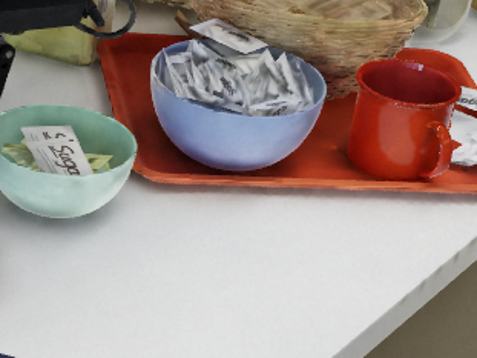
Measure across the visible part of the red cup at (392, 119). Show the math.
Actual size ≈ 8.2 cm
Opposite edges: (353, 115), (449, 125)
Size in the image = √((449 − 353)² + (125 − 115)²) = 97 px
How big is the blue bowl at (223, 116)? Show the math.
Actual size ≈ 14.9 cm
Opposite edges: (151, 63), (306, 137)
Size in the image = √((306 − 151)² + (137 − 63)²) = 172 px
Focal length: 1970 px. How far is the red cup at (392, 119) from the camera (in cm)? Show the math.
Depth = focal length × actual size ÷ size in the image = 1970 × 8.2 ÷ 97 = 166.5 cm
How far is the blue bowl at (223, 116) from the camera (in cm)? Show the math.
Depth = focal length × actual size ÷ size in the image = 1970 × 14.9 ÷ 172 = 170.7 cm
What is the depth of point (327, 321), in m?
1.468
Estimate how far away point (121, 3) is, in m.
1.939
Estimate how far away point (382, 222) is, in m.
1.620
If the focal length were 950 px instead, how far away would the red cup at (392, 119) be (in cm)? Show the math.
Depth = focal length × actual size ÷ size in the image = 950 × 8.2 ÷ 97 = 80.3 cm
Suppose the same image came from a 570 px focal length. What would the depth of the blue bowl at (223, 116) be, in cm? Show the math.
Depth = focal length × actual size ÷ size in the image = 570 × 14.9 ÷ 172 = 49.4 cm
